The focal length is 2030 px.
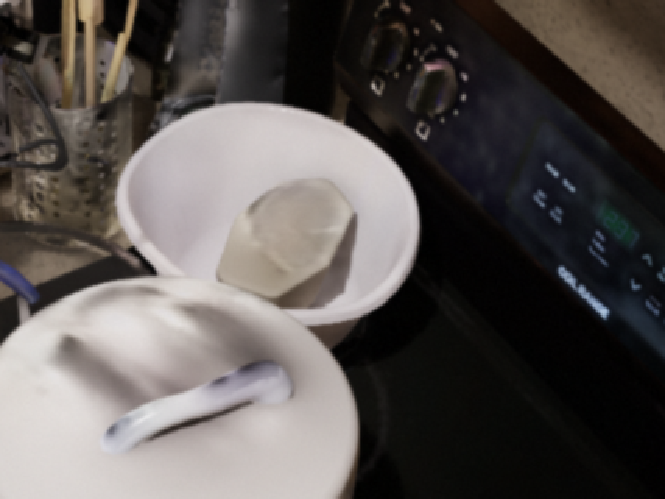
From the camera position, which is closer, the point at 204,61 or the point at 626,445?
the point at 626,445

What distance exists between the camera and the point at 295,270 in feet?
5.966

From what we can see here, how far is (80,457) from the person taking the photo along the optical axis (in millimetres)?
1449

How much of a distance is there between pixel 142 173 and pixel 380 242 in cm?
22.8

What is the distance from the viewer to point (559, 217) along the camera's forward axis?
1749 millimetres

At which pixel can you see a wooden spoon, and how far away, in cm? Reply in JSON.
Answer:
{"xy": [122, 46], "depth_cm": 195.6}

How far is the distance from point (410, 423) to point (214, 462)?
40.3cm

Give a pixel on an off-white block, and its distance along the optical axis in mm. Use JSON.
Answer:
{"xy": [279, 267], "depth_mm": 1820}

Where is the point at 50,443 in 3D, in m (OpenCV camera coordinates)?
(-0.202, 0.139, 1.457)

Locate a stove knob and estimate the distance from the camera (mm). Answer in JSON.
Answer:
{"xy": [396, 42], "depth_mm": 1856}

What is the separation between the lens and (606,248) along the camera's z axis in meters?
1.711

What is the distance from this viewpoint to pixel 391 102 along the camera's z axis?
74.57 inches

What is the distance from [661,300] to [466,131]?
258 millimetres

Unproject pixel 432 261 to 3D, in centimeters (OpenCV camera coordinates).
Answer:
(9.7, 1.1, 196.6)

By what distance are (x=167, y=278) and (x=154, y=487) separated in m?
0.216

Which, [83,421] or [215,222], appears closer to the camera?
[83,421]

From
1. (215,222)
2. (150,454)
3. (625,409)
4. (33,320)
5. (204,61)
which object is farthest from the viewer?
(204,61)

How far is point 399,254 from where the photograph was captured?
1805 millimetres

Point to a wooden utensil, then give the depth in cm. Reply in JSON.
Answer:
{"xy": [69, 41], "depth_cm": 197.5}

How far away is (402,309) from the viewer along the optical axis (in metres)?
1.933

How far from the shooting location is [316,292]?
1861 millimetres
